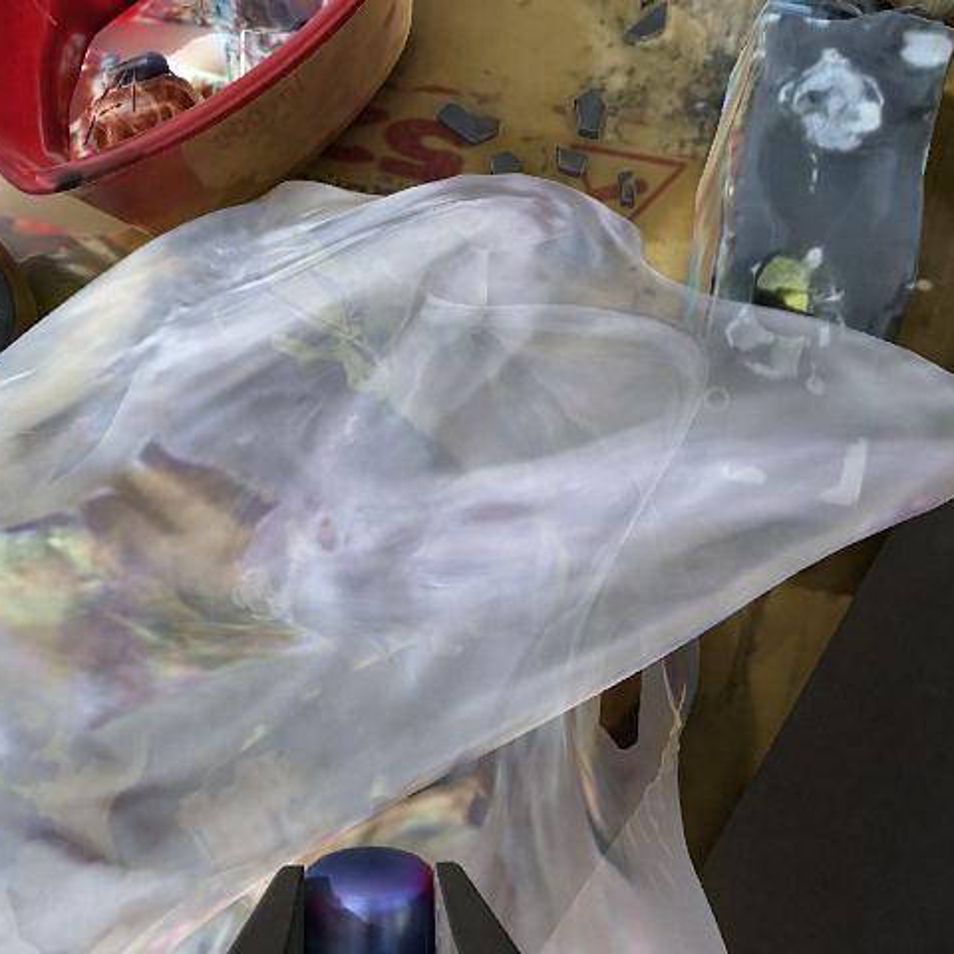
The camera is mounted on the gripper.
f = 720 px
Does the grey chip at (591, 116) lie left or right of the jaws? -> right
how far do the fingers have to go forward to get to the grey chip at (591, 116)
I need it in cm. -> 25.3
